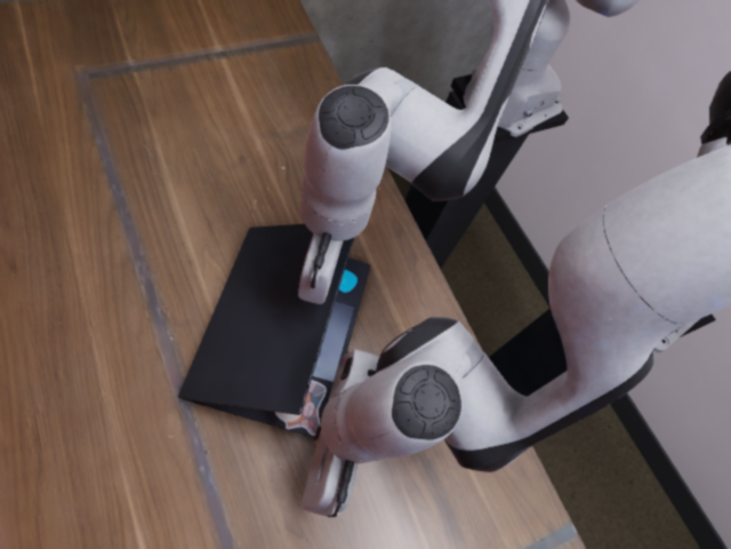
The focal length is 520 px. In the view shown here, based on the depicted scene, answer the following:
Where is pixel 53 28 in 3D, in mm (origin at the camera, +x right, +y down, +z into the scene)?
(-613, -483, 1017)

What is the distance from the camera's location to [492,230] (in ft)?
6.78

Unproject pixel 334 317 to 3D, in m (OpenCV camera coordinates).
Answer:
(-0.051, 0.069, 0.836)

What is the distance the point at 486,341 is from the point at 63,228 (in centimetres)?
139.6

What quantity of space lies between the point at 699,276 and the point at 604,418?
1.64m

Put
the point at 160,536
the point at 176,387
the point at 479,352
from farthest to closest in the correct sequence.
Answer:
the point at 176,387
the point at 160,536
the point at 479,352

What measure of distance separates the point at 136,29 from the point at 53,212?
44.9 cm

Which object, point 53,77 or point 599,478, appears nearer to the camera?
point 53,77

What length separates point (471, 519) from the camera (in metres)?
0.74

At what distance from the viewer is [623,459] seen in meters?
1.74

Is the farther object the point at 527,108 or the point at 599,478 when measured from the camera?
the point at 599,478

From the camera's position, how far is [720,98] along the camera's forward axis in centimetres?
39.2

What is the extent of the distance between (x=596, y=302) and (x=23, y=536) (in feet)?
2.36

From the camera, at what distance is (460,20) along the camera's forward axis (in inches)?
62.68

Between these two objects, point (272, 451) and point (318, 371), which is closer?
point (272, 451)

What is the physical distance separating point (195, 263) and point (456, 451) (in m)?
0.51

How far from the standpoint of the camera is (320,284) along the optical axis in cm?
63.1

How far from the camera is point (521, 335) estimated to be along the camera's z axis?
116.1cm

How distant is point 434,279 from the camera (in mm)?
910

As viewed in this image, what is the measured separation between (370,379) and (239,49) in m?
0.83

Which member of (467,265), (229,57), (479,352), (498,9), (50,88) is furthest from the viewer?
(467,265)

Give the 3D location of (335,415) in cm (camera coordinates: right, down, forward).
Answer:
(-3.4, 15.7, 57.5)

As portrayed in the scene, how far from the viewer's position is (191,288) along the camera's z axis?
2.713 feet
